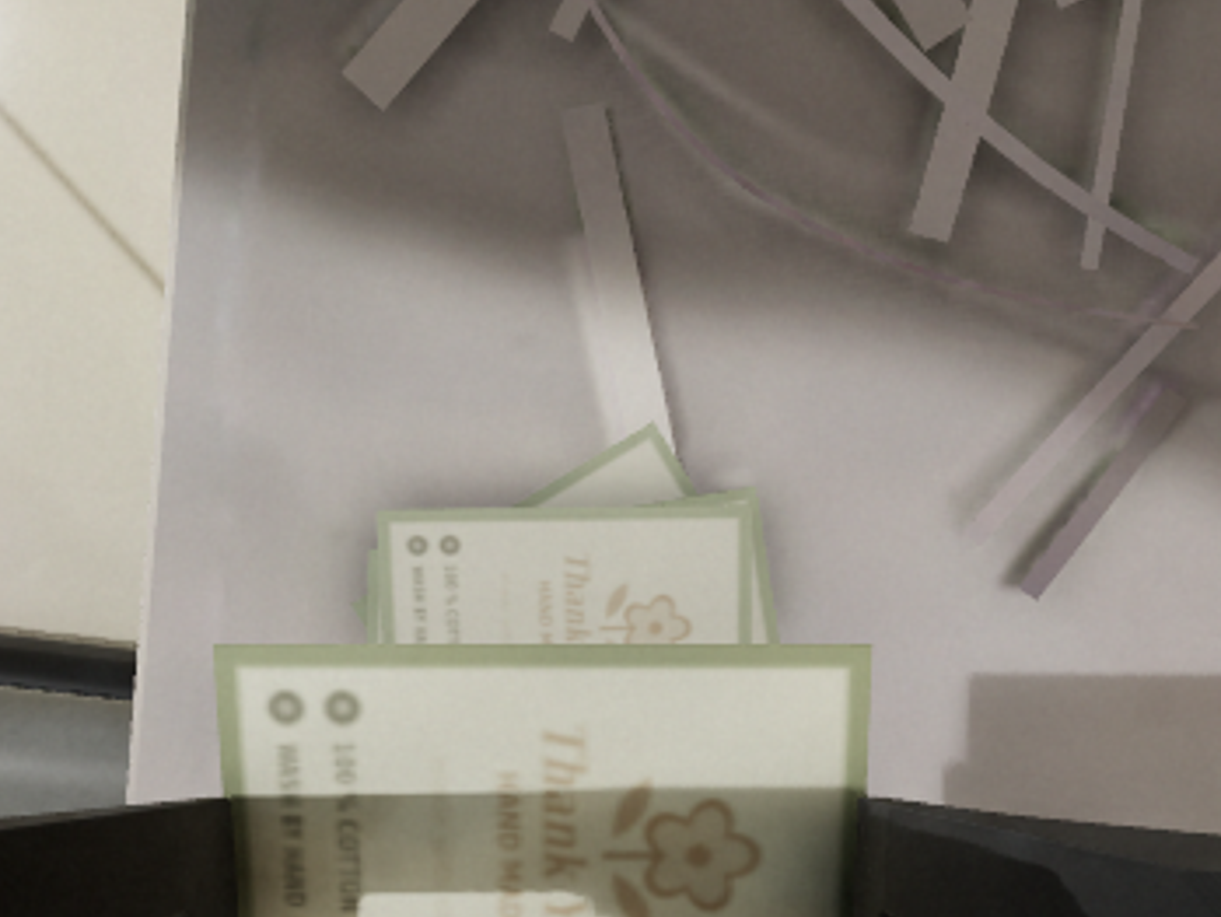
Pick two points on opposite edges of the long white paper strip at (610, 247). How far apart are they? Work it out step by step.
Real size: about 5.5 cm
Opposite edges: (581, 105), (647, 425)
Size in pixels = sqrt((647 - 581)^2 + (425 - 105)^2) = 327 px
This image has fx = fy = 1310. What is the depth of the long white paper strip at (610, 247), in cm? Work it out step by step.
Depth = focal length * real size / size in pixels = 1310 * 5.5 / 327 = 22.0 cm
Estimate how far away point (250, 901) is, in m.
0.134
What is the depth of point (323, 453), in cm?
23.3
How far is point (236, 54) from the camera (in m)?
0.220
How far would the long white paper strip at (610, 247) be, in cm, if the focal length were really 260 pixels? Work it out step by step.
Depth = focal length * real size / size in pixels = 260 * 5.5 / 327 = 4.4 cm
